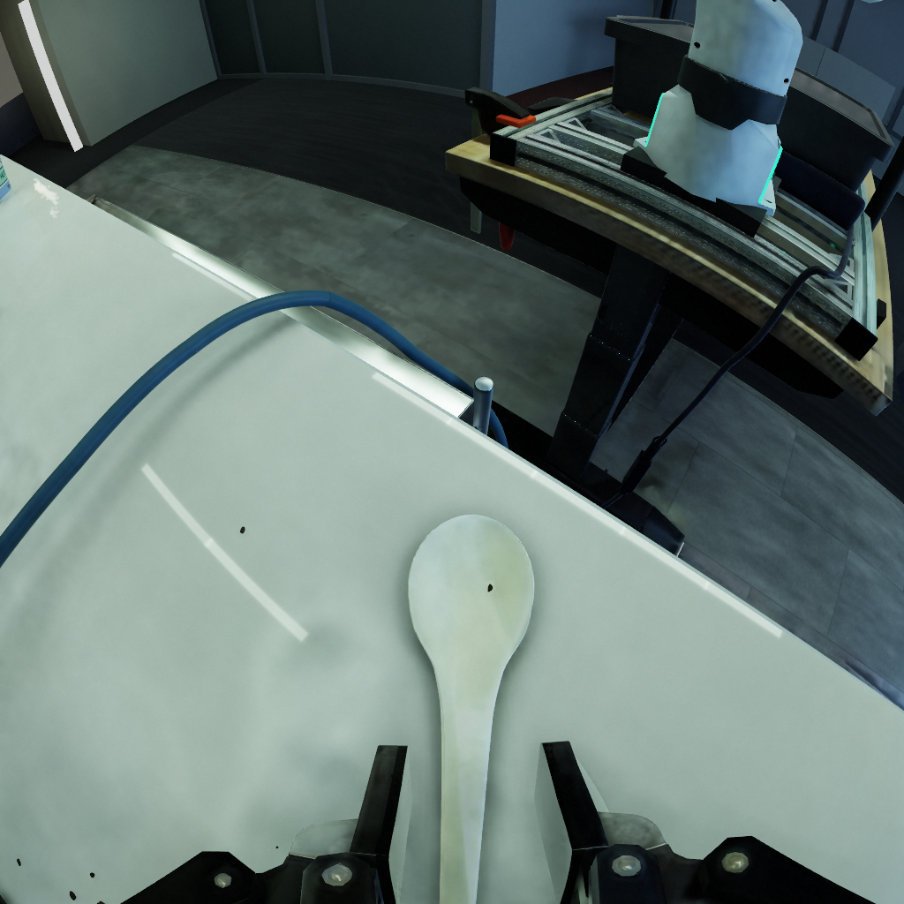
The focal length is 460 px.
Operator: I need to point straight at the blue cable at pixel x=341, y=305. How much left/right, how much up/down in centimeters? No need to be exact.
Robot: 6 to the left, then 15 up
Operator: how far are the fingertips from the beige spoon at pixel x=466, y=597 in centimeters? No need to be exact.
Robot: 6
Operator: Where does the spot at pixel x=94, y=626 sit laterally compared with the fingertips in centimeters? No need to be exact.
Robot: 14 to the left
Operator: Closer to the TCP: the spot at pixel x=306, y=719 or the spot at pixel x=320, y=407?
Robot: spot at pixel x=306, y=719
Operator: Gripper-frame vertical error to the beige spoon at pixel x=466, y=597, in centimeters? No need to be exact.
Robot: 3 up
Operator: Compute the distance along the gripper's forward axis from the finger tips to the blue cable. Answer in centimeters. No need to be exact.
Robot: 12
